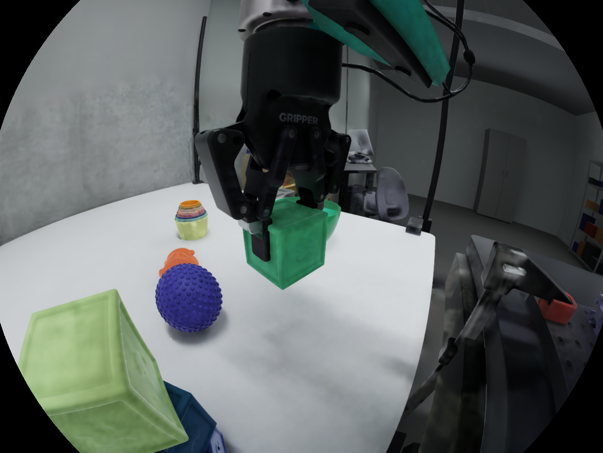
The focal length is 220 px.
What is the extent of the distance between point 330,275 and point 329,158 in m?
0.223

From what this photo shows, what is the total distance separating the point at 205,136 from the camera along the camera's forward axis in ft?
0.350

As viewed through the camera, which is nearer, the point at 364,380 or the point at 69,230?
the point at 364,380

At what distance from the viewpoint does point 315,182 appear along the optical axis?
0.177 metres

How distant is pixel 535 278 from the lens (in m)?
0.088

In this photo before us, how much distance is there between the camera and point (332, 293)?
32.4cm

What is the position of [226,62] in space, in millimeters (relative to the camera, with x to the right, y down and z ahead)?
(-519, -1138, 1156)

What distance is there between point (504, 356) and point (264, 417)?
0.658ft

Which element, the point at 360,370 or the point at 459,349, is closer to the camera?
the point at 459,349

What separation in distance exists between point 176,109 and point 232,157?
1.174 metres

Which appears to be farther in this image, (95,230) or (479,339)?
(95,230)

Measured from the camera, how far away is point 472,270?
0.715 ft

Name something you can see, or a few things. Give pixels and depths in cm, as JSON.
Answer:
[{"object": "rainbow stacking cups", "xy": [193, 232], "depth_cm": 45.9}, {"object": "green block", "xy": [301, 248], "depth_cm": 17.4}]

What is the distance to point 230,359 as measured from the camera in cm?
20.3

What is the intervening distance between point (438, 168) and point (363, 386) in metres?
0.611

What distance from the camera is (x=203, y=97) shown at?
112.6 cm

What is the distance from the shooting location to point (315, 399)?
16.5 cm

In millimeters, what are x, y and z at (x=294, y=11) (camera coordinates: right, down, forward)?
(-4, -129, 85)
